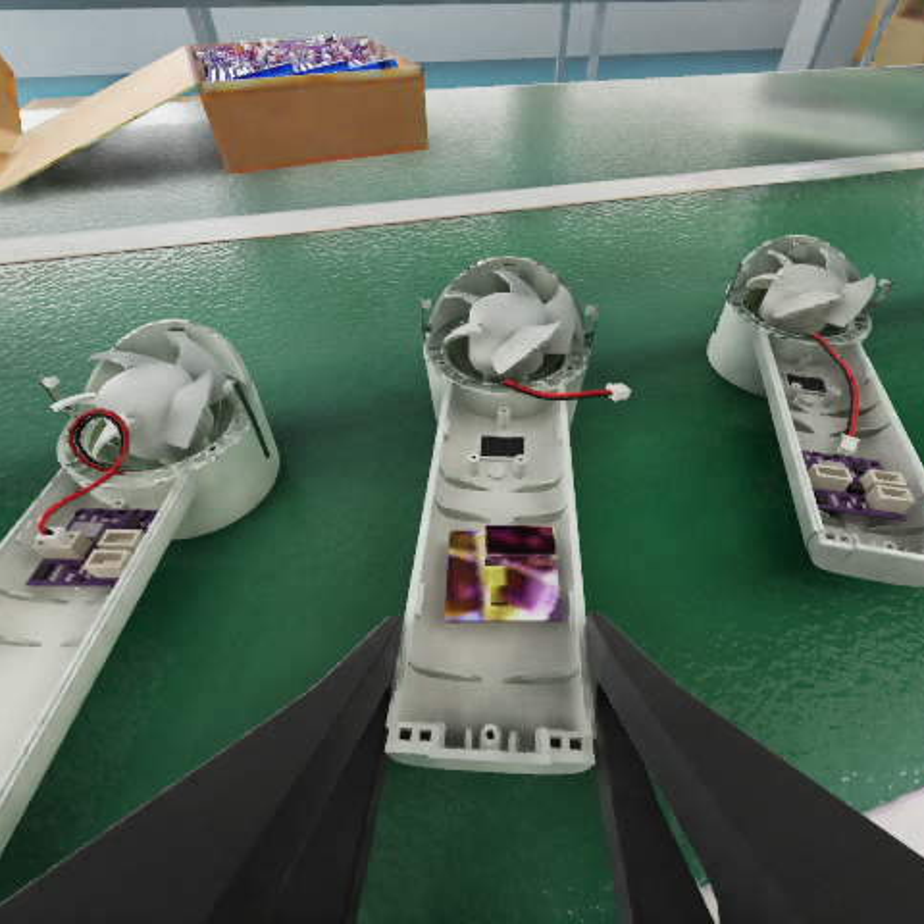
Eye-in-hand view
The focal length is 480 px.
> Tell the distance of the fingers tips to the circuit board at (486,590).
1.2 cm
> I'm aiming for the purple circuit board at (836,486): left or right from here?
right
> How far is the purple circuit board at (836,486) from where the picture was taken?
16.0 cm
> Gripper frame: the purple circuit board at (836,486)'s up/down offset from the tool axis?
1.0 cm up
